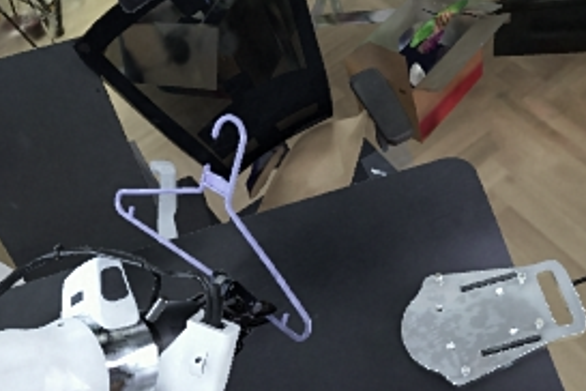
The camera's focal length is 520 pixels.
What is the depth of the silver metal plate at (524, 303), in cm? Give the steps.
Actual size ≈ 28.1 cm
Opposite edges: (408, 349), (568, 278)
Size in pixels = sqrt((568 - 408)^2 + (349 - 278)^2) = 175 px
Depth = focal length * actual size / size in pixels = 520 * 28.1 / 175 = 83.5 cm
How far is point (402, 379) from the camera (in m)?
0.826
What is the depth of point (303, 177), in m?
1.432
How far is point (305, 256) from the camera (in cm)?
98.6
